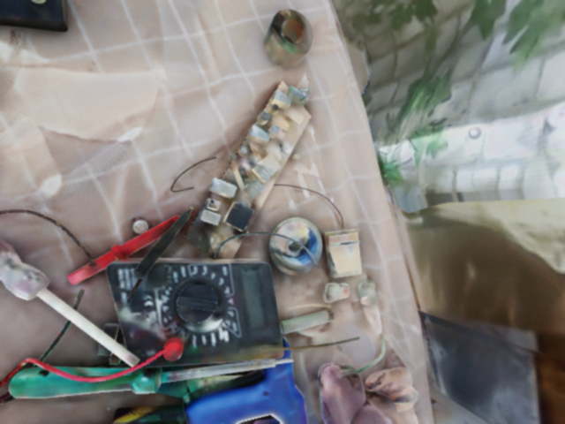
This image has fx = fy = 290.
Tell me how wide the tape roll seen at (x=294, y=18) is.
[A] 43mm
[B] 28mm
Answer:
A
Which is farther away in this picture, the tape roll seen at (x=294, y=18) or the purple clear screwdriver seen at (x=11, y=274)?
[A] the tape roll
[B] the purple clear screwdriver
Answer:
A
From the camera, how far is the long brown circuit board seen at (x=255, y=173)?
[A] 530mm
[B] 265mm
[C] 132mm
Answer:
B
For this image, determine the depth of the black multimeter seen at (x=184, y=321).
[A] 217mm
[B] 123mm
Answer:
A
